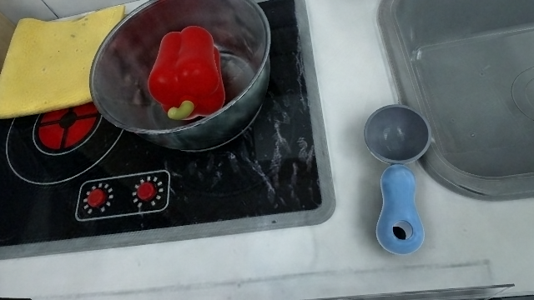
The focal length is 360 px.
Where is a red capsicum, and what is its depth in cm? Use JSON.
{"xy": [186, 87], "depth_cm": 22.2}
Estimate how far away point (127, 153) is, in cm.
25.8
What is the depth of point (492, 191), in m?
0.19
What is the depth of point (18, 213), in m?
0.26
